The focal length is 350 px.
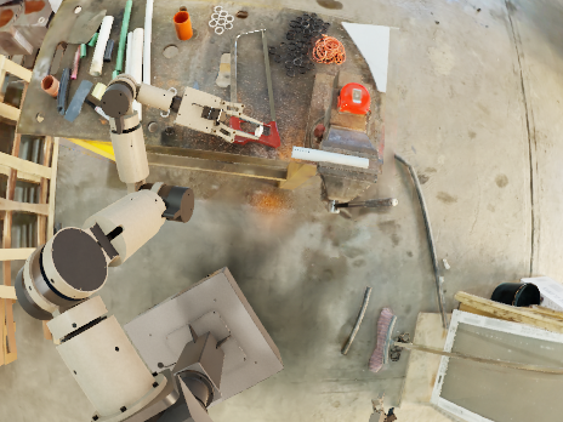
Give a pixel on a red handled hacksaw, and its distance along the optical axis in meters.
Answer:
[272,125], 0.927 meters

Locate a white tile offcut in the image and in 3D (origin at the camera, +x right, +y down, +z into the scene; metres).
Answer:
(370, 35), at (0.284, -0.564, 0.990)

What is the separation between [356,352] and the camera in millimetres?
1708

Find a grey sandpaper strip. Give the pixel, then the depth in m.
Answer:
(83,87), 0.889 m

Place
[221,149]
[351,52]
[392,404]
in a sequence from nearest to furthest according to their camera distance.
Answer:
[221,149] < [351,52] < [392,404]

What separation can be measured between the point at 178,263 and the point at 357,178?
1.154 meters

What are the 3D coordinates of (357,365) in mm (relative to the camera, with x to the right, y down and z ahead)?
(394, 834, 1702)

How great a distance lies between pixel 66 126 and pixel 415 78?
6.101 feet

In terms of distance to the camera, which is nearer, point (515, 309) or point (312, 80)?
point (312, 80)

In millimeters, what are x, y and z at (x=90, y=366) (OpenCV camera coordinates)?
(-289, 237, 433)

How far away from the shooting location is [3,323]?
1.380 metres

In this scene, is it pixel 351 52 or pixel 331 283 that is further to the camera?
pixel 331 283

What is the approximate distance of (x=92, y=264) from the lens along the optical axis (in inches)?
18.98

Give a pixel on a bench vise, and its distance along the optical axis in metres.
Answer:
(330, 135), 0.786 metres

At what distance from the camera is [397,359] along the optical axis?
5.664 ft

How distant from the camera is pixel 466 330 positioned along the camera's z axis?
1.643 m

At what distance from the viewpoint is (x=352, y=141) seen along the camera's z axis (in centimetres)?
78.8

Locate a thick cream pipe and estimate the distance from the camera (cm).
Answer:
(136, 64), 88.1 cm

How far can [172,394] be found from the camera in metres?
0.451

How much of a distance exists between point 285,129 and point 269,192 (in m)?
0.794

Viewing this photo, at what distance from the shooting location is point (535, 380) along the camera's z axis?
1152 millimetres

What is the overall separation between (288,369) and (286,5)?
2.057m
